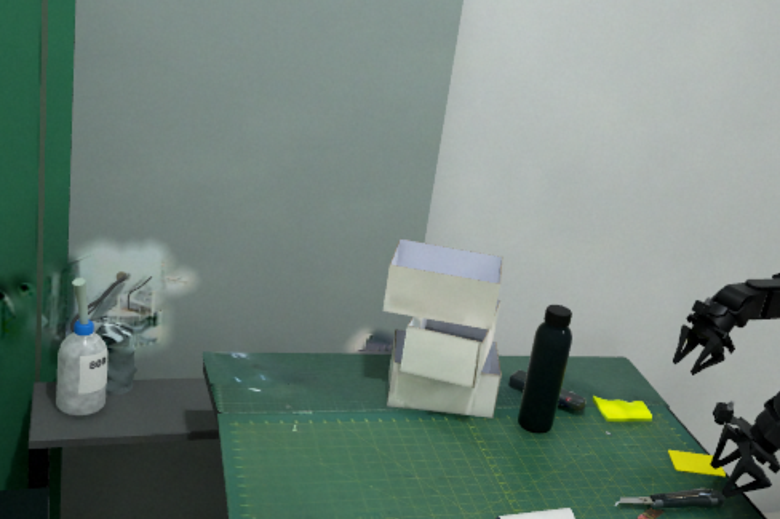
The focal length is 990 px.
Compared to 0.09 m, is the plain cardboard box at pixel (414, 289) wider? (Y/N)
Y

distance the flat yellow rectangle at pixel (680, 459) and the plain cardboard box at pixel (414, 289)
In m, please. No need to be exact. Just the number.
0.6

